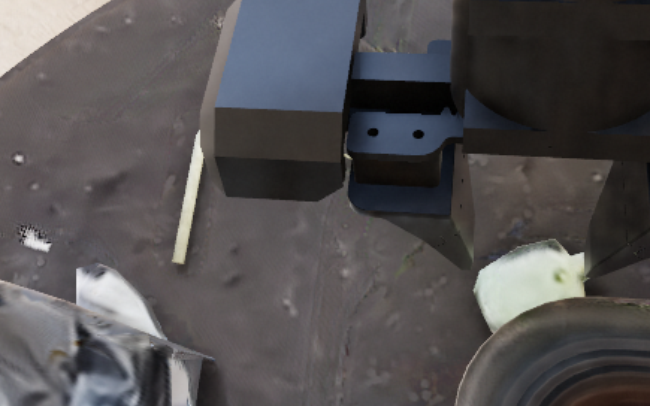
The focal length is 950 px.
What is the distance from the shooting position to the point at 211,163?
0.834 ft

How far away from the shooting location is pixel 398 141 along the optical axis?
25.0 centimetres

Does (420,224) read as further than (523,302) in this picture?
No

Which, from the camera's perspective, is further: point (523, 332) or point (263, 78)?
point (523, 332)

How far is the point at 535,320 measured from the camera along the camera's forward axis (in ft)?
0.885

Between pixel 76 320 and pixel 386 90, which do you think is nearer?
pixel 386 90

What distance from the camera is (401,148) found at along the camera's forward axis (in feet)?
0.814

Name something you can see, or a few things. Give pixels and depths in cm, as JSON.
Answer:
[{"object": "cream stalk", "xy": [193, 166], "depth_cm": 43.0}]

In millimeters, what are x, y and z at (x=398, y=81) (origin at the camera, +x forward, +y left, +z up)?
(253, -19, 32)

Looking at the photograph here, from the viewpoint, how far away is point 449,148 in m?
0.270

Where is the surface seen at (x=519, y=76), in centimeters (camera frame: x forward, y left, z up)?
(21.6, -4.4, 2.9)

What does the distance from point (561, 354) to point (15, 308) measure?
18.3 cm

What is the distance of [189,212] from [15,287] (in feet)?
0.346

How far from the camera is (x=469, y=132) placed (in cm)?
22.9

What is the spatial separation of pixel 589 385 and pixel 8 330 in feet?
0.634

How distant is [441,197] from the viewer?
261mm

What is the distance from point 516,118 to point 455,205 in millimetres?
46

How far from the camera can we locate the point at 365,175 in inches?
10.32
